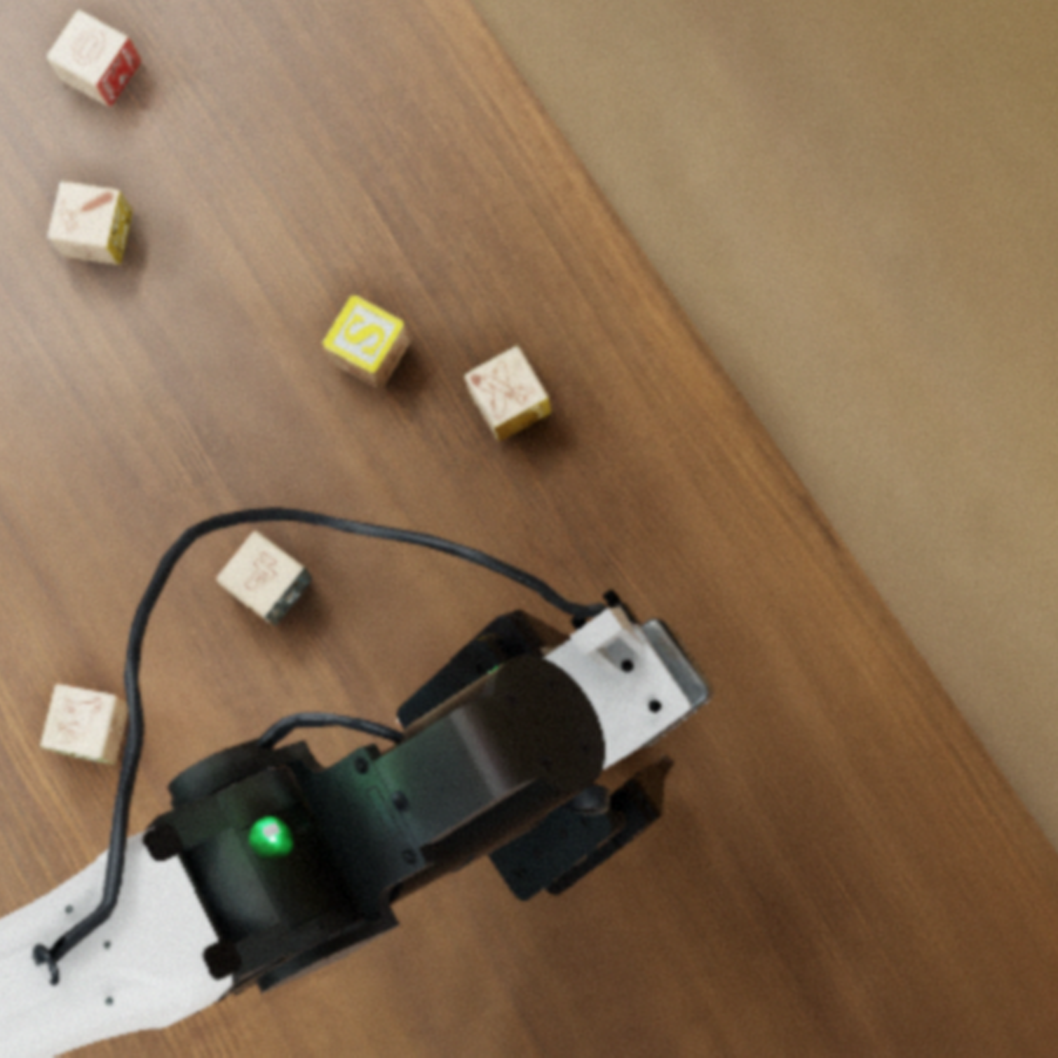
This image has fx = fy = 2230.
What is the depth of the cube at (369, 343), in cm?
111.5
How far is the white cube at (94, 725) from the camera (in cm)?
105.5
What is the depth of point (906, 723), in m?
1.06
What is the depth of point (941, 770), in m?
1.05
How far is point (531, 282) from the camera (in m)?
1.11
